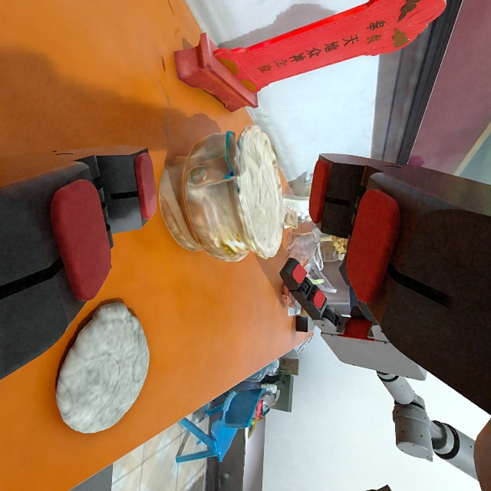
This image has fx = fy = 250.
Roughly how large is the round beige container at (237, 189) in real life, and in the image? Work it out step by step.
Physical span ≈ 15.3 cm
Edge pixels: (201, 138), (245, 256)
Span in the image = √((245 − 201)² + (256 − 138)²) = 126 px
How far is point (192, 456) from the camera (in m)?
1.428
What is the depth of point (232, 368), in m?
0.448
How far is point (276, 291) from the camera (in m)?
0.715
